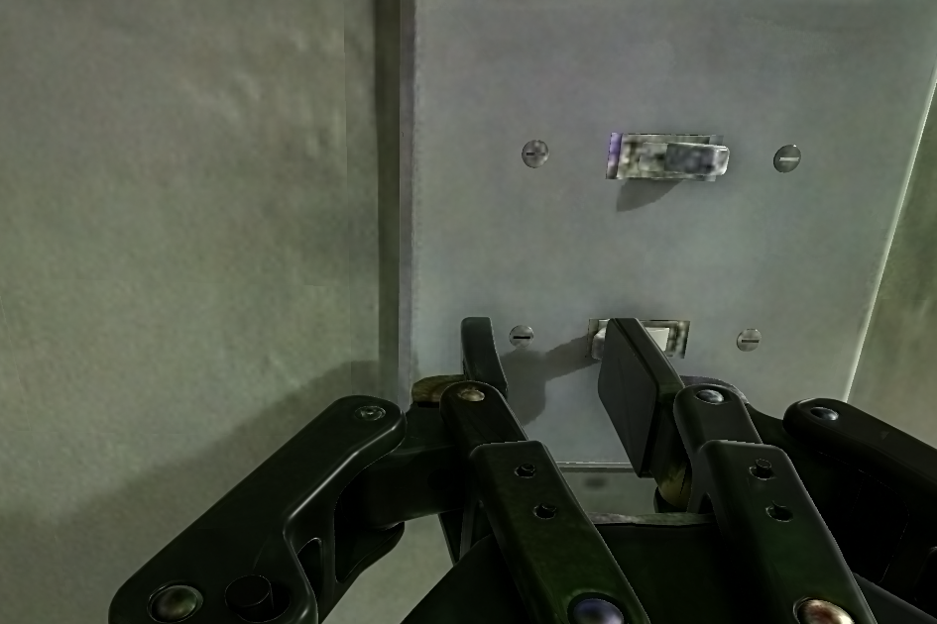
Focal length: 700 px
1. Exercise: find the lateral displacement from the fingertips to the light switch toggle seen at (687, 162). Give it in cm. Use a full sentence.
The TCP must translate sideways to align with the light switch toggle seen at (687, 162), by 3.1 cm right.
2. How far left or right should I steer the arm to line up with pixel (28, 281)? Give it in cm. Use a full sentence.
The off-center distance of pixel (28, 281) from the gripper centerline is 13.2 cm left.
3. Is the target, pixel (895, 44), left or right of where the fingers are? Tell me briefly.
To center on pixel (895, 44), the arm must translate right.
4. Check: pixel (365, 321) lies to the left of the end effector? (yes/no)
yes
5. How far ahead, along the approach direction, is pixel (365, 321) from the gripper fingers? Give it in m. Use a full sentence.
Ignoring sideways offset, pixel (365, 321) is ahead of the fingertips along the tool axis by 0.017 m.
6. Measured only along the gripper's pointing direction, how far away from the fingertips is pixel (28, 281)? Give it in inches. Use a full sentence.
Depth-wise, along the approach, pixel (28, 281) lies in front of the fingers by 0.7 in.
